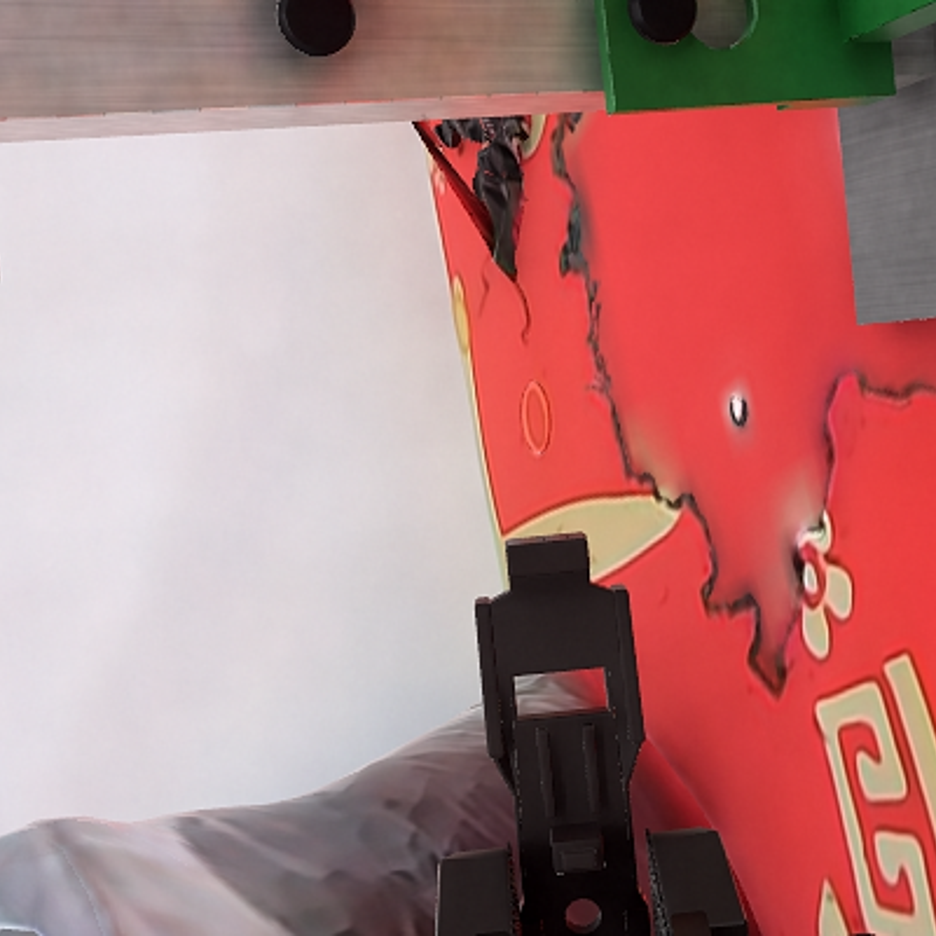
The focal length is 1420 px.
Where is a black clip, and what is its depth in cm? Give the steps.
Pixel: (553, 771)
Edge pixels: (487, 745), (645, 730)
Apparent span = √((645 − 487)² + (745 − 730)²) = 159 px
Physical span ≈ 1.9 cm
Depth = focal length × physical span / apparent span = 1420 × 1.9 / 159 = 17.0 cm
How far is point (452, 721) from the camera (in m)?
0.54
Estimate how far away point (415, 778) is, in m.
0.48
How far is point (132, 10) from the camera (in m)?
0.25
